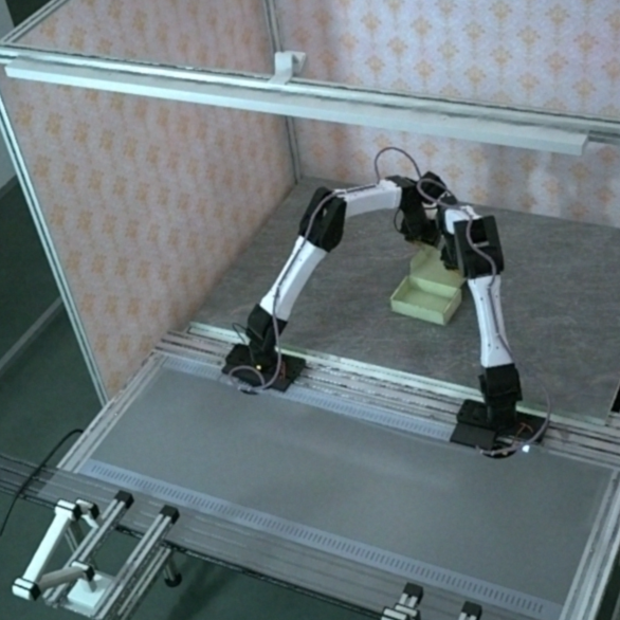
Is the light green paper box at column 422, row 270 nearer than 5.7 m to the camera or not? Return JSON. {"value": true}
Can you tell if the surface at column 320, row 35 is more than 6.2 m away from the camera? Return JSON. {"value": false}
Please report the distance between the lens and the surface at column 613, row 298. In meters, please. Return JSON. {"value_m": 2.70}
Who's farther from the camera here, the surface at column 404, row 121 or the surface at column 431, row 195? Return JSON. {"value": "surface at column 431, row 195"}
